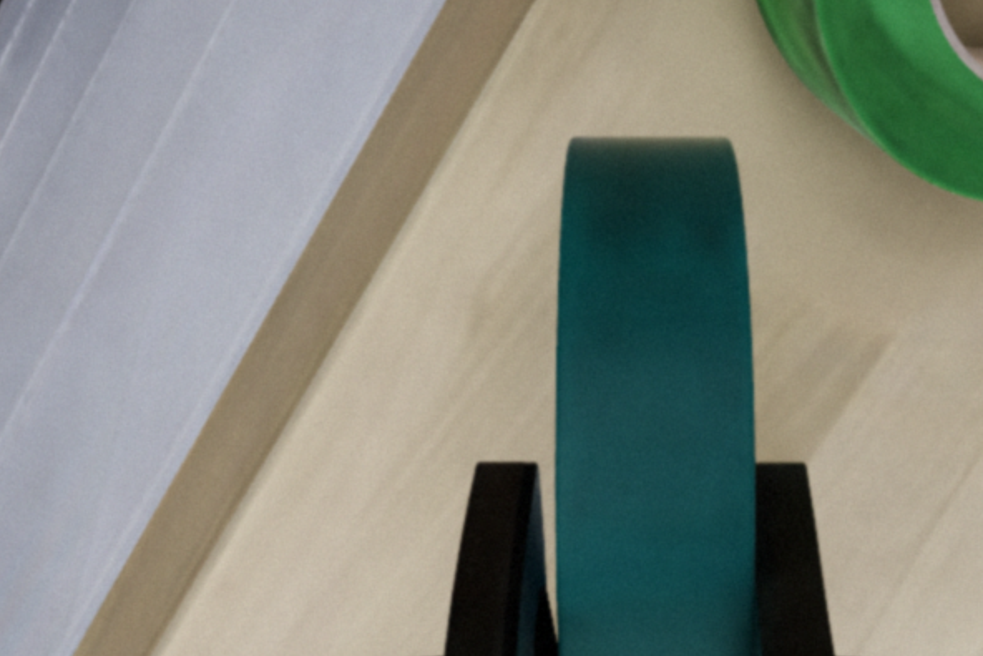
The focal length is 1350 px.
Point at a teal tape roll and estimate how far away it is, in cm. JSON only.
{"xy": [661, 203], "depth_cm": 14.5}
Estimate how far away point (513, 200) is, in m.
0.23
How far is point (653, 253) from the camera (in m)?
0.14
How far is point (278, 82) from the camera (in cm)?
32.7
